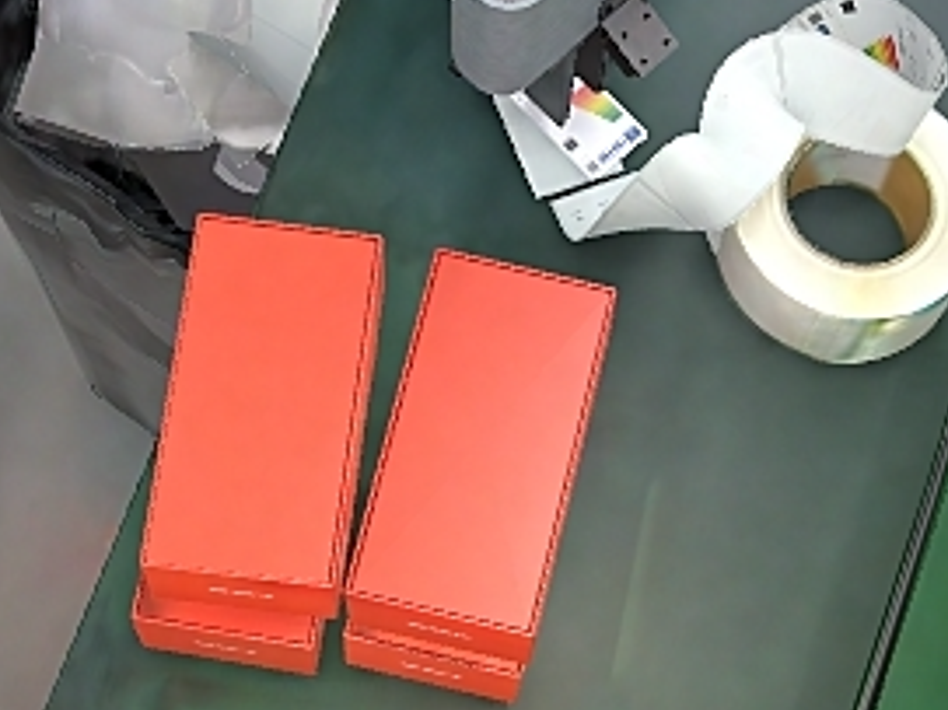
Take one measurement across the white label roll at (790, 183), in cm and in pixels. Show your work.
Physical size ≈ 17.7 cm
Edges: (710, 86), (918, 338)
Size in the image = sqrt((918 - 710)^2 + (338 - 86)^2) = 327 px
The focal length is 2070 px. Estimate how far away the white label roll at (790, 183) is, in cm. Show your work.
Depth = focal length * physical size / size in the image = 2070 * 17.7 / 327 = 112.0 cm
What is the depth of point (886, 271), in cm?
108.3
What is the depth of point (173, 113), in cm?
135.4
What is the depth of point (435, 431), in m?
0.986
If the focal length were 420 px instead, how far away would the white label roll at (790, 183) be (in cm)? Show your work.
Depth = focal length * physical size / size in the image = 420 * 17.7 / 327 = 22.7 cm
